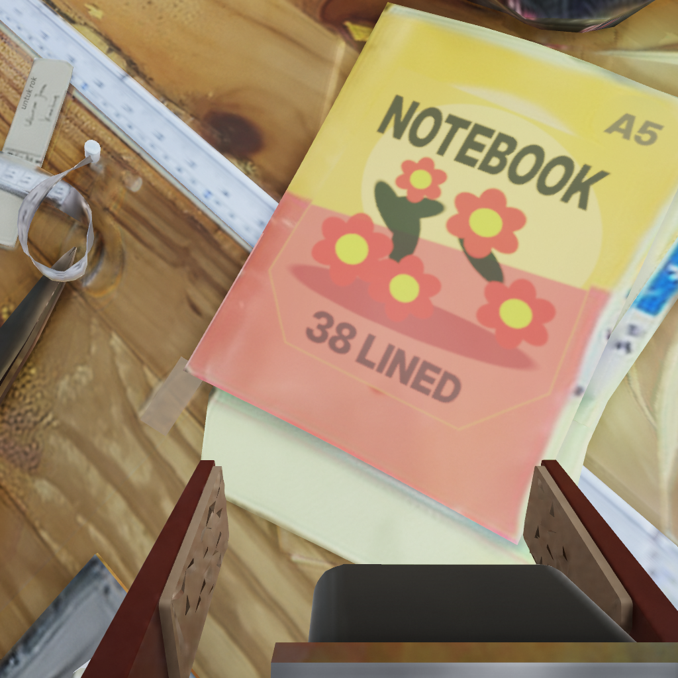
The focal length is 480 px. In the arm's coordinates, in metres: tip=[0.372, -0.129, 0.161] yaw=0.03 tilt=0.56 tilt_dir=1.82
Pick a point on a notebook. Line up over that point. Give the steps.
Notebook: pixel (481, 349)
Spot straight below the gripper: (388, 469)
Offset right in the image ≈ 0.041 m
Offset up in the image ≈ 0.051 m
Image right, in the arm's axes = (cos(yaw), sin(yaw)) = (cos(0.03), sin(0.03)) = (1.000, 0.030)
Image up, in the arm's axes = (-sin(yaw), cos(yaw)) = (-0.030, 1.000)
Move = offset right × image right + offset up × image up = 0.041 × (1.000, 0.030) + 0.051 × (-0.030, 1.000) = (0.039, 0.052) m
Goal = tip + move = (0.372, -0.129) + (0.039, 0.052) = (0.411, -0.077) m
Distance to move = √(0.039² + 0.052²) = 0.065 m
Lined up before the move (within 0.02 m)? 0.065 ≥ 0.02, so no
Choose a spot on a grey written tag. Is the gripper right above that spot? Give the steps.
Grey written tag: pixel (24, 139)
Spot straight below the gripper: (388, 469)
Offset right in the image ≈ -0.199 m
Offset up in the image ≈ 0.175 m
Image right, in the arm's axes = (cos(yaw), sin(yaw)) = (cos(0.03), sin(0.03)) = (1.000, 0.030)
Image up, in the arm's axes = (-sin(yaw), cos(yaw)) = (-0.030, 1.000)
Move = offset right × image right + offset up × image up = -0.199 × (1.000, 0.030) + 0.175 × (-0.030, 1.000) = (-0.204, 0.169) m
Goal = tip + move = (0.372, -0.129) + (-0.204, 0.169) = (0.168, 0.040) m
Distance to move = √((-0.204)² + 0.169²) = 0.265 m
Lined up (within 0.02 m)? 0.265 ≥ 0.02, so no
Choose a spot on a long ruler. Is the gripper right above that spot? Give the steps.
Long ruler: pixel (236, 211)
Spot straight below the gripper: (388, 469)
Offset right in the image ≈ -0.074 m
Offset up in the image ≈ 0.125 m
Image right, in the arm's axes = (cos(yaw), sin(yaw)) = (cos(0.03), sin(0.03)) = (1.000, 0.030)
Image up, in the arm's axes = (-sin(yaw), cos(yaw)) = (-0.030, 1.000)
Move = offset right × image right + offset up × image up = -0.074 × (1.000, 0.030) + 0.125 × (-0.030, 1.000) = (-0.078, 0.123) m
Goal = tip + move = (0.372, -0.129) + (-0.078, 0.123) = (0.294, -0.006) m
Distance to move = √((-0.078)² + 0.123²) = 0.146 m
Lined up (within 0.02 m)? 0.146 ≥ 0.02, so no
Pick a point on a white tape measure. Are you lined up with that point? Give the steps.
White tape measure: pixel (53, 192)
Spot straight below the gripper: (388, 469)
Offset right in the image ≈ -0.174 m
Offset up in the image ≈ 0.139 m
Image right, in the arm's axes = (cos(yaw), sin(yaw)) = (cos(0.03), sin(0.03)) = (1.000, 0.030)
Image up, in the arm's axes = (-sin(yaw), cos(yaw)) = (-0.030, 1.000)
Move = offset right × image right + offset up × image up = -0.174 × (1.000, 0.030) + 0.139 × (-0.030, 1.000) = (-0.178, 0.134) m
Goal = tip + move = (0.372, -0.129) + (-0.178, 0.134) = (0.194, 0.005) m
Distance to move = √((-0.178)² + 0.134²) = 0.223 m
Lined up (within 0.02 m)? 0.223 ≥ 0.02, so no
